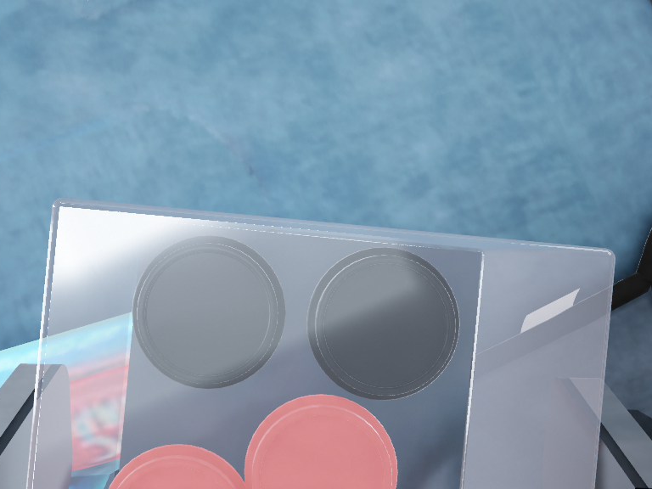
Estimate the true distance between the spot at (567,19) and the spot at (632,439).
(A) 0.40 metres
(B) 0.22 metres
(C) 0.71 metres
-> (B) 0.22 metres
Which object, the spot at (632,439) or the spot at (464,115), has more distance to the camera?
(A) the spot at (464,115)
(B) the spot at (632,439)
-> (A) the spot at (464,115)
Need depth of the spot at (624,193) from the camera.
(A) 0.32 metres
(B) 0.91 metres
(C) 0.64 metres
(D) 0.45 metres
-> (A) 0.32 metres
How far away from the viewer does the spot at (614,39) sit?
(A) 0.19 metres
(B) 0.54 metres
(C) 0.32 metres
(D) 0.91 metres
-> (C) 0.32 metres
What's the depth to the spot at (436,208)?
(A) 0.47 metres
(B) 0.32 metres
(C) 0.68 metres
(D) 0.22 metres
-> (B) 0.32 metres
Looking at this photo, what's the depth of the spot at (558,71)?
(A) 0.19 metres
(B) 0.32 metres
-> (B) 0.32 metres
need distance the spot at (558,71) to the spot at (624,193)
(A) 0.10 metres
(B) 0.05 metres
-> (B) 0.05 metres
